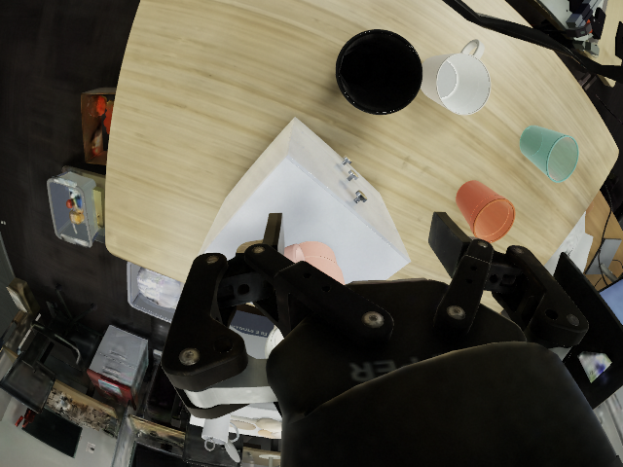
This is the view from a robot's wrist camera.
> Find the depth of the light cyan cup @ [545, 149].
11.8 in.
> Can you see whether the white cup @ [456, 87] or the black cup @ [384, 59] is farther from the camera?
The white cup.
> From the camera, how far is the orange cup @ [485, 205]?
13.5 in.
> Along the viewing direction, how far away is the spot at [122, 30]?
34.7 in.
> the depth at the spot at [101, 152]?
46.9 in.
